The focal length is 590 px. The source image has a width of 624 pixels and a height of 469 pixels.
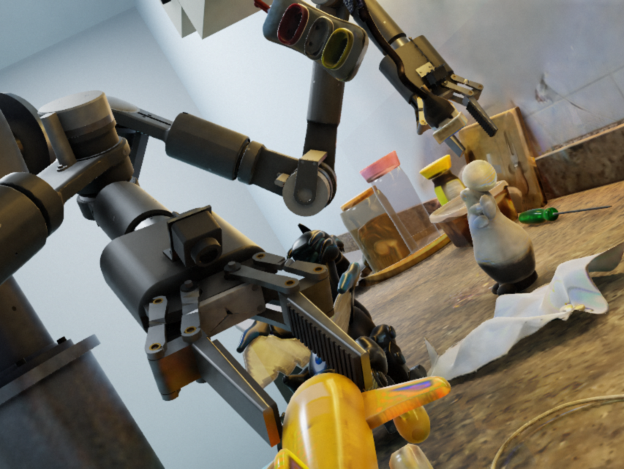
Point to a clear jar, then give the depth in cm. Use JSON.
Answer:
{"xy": [407, 220], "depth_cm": 116.3}

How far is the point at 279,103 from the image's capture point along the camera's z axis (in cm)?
206.7

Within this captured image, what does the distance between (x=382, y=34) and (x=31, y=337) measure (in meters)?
0.682

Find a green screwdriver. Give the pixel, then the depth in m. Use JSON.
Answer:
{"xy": [551, 215], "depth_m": 0.839}

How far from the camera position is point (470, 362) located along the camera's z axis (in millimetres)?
502

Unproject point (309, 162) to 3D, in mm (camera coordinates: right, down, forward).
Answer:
(-4, -112, 915)

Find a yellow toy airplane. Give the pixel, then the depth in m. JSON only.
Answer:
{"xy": [316, 410], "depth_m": 0.239}

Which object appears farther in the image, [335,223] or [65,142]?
[335,223]

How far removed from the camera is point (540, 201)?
0.977m

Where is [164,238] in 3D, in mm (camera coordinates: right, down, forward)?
(-98, 3, 390)

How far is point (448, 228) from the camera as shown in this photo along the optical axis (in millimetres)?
1041

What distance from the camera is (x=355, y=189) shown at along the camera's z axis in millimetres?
1862

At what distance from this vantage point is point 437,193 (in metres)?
1.130

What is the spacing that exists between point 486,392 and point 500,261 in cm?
19.9

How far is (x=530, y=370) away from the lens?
0.450 meters

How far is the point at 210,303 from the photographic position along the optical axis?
332mm

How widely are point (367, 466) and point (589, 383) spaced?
23.8 cm

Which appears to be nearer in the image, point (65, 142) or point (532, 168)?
point (65, 142)

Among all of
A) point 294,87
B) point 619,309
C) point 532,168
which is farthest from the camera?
point 294,87

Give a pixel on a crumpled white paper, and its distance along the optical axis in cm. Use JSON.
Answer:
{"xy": [508, 327], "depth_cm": 48.8}

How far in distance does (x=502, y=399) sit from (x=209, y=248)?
0.250 metres
